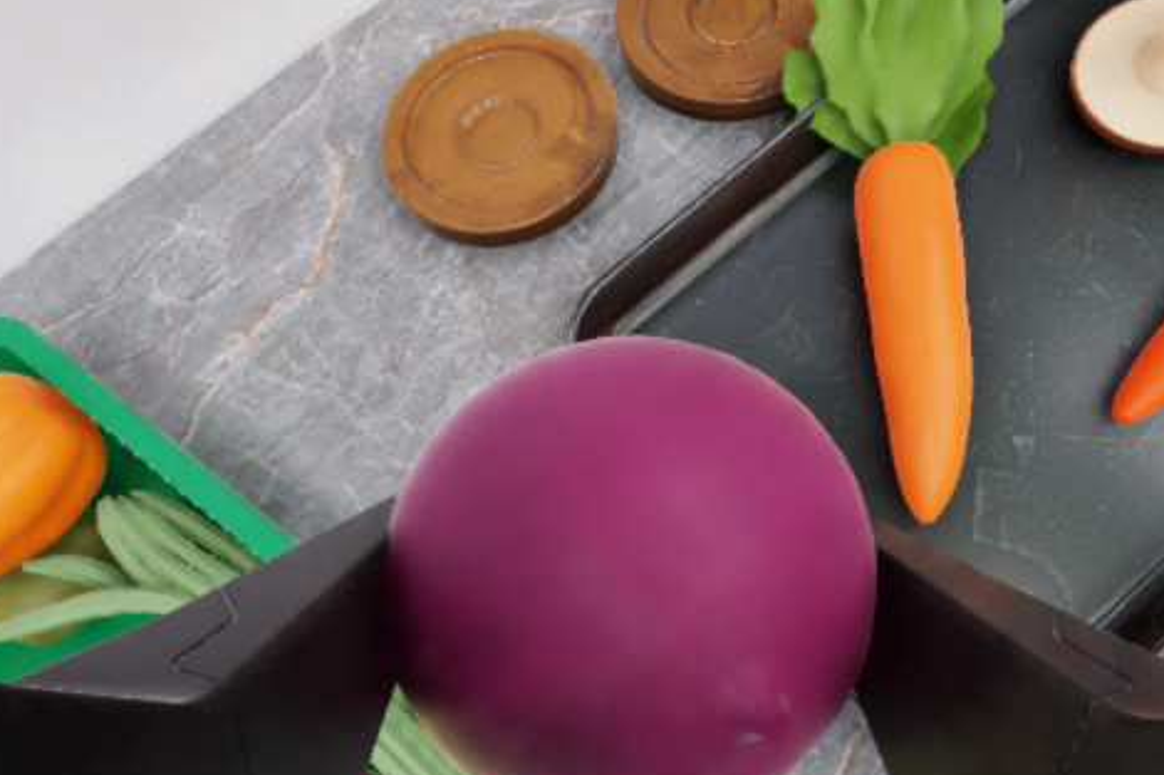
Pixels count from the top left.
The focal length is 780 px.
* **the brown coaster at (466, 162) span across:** 110 millimeters.
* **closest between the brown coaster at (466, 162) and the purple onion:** The purple onion.
